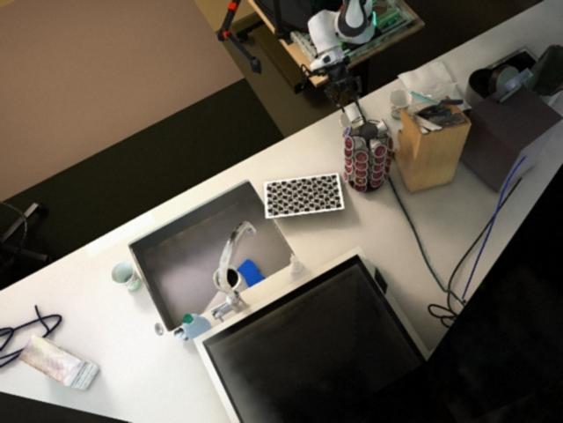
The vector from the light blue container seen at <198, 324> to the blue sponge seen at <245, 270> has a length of 44 cm.
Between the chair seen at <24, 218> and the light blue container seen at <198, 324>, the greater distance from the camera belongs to the chair.
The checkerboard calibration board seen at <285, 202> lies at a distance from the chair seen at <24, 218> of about 167 cm.
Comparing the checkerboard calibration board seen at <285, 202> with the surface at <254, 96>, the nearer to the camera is the checkerboard calibration board seen at <285, 202>.
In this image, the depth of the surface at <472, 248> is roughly 209 cm.
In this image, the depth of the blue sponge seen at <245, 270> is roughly 231 cm.
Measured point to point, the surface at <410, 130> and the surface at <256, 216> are 78 cm apart.
